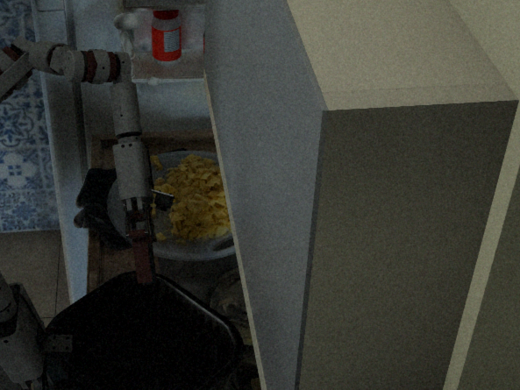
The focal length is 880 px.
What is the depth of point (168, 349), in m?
1.384
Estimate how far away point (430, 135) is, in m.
0.467
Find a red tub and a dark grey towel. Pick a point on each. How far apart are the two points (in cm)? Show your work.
Red tub: pixel (166, 22), depth ≈ 174.8 cm
Dark grey towel: pixel (89, 198), depth ≈ 169.5 cm
Gap across the image ≈ 38.0 cm
Depth gap = 174.8 - 169.5 = 5.3 cm
Total distance = sqrt(gap across the image^2 + depth gap^2) = sqrt(38.0^2 + 5.3^2) = 38.4 cm
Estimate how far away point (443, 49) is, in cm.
50.1
